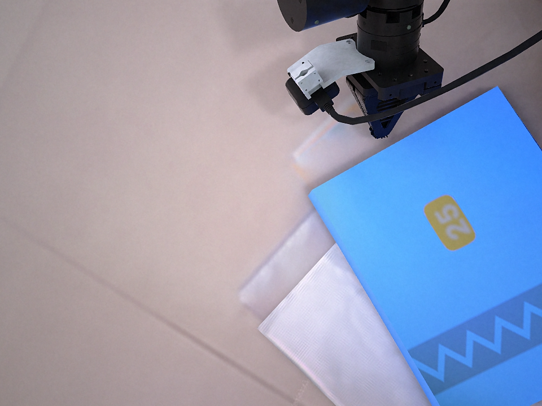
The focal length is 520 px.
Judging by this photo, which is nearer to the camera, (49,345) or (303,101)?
(303,101)

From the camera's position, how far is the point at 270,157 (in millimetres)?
610

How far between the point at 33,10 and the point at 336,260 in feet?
1.678

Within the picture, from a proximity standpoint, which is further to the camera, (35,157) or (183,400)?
(35,157)

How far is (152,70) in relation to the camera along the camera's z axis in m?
0.648

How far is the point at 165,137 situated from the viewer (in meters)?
0.639

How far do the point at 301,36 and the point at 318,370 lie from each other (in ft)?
1.267

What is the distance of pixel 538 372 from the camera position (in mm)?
509

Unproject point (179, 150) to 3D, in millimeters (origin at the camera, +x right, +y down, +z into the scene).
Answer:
(-111, -64, 634)

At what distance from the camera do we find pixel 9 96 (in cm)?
68.8

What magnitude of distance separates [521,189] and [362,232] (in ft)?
0.546

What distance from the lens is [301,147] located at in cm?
60.3

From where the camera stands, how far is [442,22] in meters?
0.578

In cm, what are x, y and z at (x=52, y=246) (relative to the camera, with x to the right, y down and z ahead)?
(-27.7, 5.5, 66.2)

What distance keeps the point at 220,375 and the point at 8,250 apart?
0.320 metres

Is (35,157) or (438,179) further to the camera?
(35,157)

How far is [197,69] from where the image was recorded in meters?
0.635
